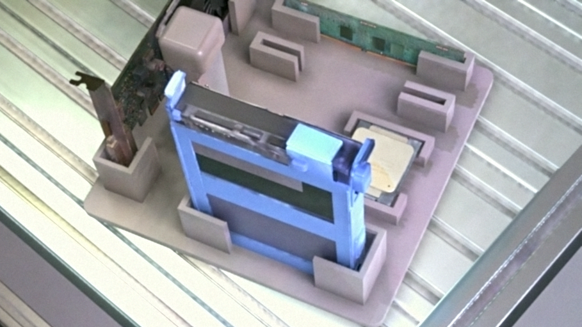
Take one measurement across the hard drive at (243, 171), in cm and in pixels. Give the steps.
Actual span ~ 11.4 cm
Edge pixels: (176, 147), (363, 214)
Span in the image = sqrt((363 - 176)**2 + (214 - 147)**2) = 199 px
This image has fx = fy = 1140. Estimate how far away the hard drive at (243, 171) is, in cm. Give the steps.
Distance = focal length * actual span / span in the image = 1140 * 11.4 / 199 = 65.3 cm
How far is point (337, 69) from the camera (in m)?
0.80
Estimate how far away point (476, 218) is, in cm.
75.0
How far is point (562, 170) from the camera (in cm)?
75.9
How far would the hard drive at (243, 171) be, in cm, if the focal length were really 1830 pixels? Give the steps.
Distance = focal length * actual span / span in the image = 1830 * 11.4 / 199 = 104.8 cm
